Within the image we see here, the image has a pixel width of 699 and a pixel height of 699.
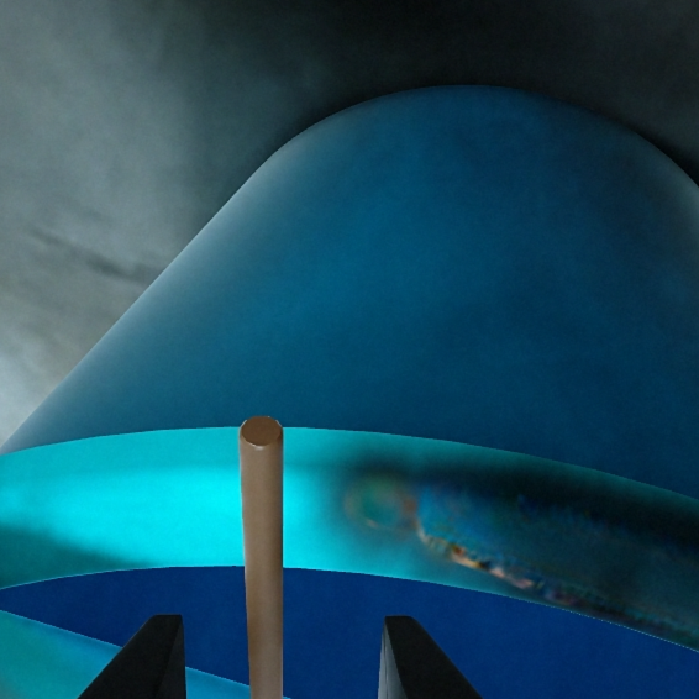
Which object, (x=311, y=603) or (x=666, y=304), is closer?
(x=666, y=304)

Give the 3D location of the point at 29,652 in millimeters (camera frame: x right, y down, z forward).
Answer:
(-53, 50, 179)

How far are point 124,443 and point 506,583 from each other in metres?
0.068

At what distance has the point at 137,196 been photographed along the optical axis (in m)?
0.517

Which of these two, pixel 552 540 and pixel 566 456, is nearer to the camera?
pixel 552 540

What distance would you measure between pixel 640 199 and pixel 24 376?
350 mm

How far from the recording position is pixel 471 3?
17.49 inches

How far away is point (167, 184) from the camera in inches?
20.12

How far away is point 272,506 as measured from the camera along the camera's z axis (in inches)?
2.95

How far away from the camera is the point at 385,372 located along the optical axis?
0.240 meters

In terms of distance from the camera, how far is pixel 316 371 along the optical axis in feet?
0.797

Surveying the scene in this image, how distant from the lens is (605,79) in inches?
17.80

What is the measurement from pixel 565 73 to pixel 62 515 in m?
0.334

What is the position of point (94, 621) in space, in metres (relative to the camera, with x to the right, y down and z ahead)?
(-0.106, 0.113, 0.453)

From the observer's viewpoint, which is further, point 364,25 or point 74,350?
point 74,350

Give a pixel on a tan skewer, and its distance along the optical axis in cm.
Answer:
[261, 534], 7.7 cm

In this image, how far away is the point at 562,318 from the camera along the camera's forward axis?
0.273 m

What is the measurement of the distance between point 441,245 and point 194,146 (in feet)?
0.735
